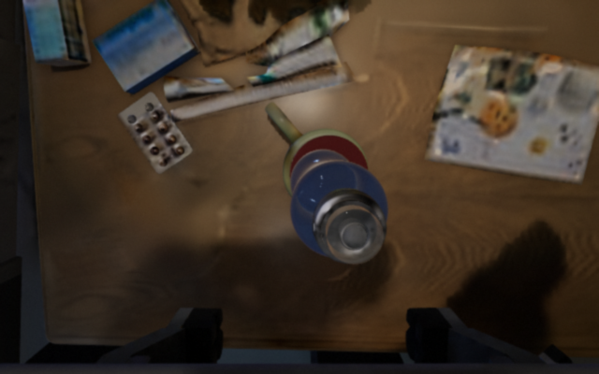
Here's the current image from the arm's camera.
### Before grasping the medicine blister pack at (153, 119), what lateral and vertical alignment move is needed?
Left: 198 mm and up: 91 mm.

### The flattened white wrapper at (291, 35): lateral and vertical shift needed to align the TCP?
Left: 16 mm and up: 196 mm.

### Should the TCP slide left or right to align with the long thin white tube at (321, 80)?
Right.

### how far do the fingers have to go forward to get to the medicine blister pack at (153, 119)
Roughly 369 mm.

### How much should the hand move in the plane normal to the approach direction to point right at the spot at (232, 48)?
Left: 91 mm and up: 180 mm.

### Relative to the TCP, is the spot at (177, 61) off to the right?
No.

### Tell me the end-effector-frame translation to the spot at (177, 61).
Left: 159 mm, up: 162 mm and forward: 355 mm.

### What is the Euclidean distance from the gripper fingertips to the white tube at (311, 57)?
Roughly 400 mm.

